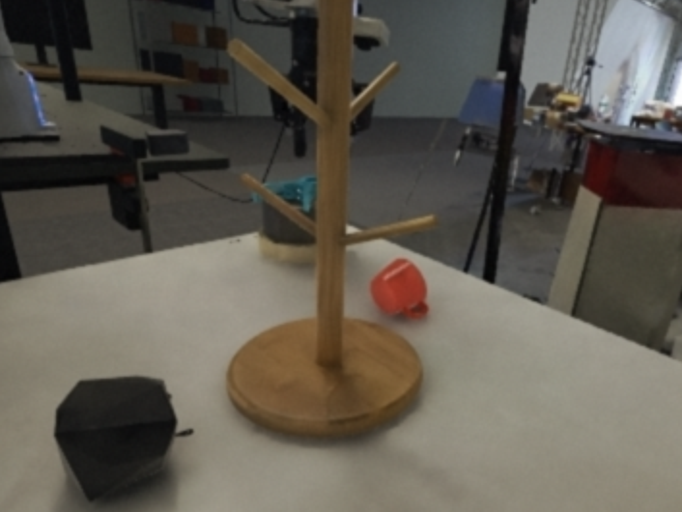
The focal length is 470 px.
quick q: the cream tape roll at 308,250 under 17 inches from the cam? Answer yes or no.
No
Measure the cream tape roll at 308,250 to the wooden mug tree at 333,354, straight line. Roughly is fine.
Approximately 10 inches
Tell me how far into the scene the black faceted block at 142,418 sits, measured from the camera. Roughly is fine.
Approximately 12 inches
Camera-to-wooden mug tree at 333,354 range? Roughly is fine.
Approximately 16 inches
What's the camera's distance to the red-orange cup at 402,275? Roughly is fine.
Approximately 20 inches
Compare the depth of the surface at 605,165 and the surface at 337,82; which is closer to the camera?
The surface at 337,82
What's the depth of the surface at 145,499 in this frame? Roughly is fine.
Approximately 12 inches
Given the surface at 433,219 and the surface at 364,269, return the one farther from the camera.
The surface at 364,269
